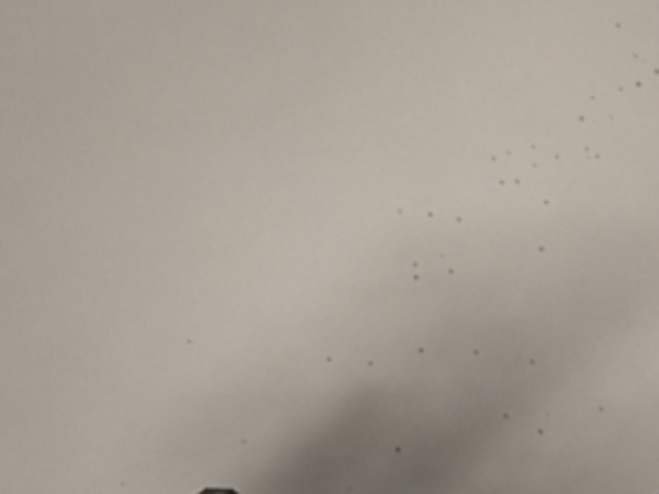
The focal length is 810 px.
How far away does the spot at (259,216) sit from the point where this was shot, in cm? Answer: About 25.9 cm
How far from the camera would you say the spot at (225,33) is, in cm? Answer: About 26.1 cm
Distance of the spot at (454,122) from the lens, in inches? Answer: About 9.9 in
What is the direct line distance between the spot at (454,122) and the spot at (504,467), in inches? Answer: About 4.3 in
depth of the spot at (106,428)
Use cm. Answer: About 26.4 cm
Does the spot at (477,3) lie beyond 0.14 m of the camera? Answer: Yes
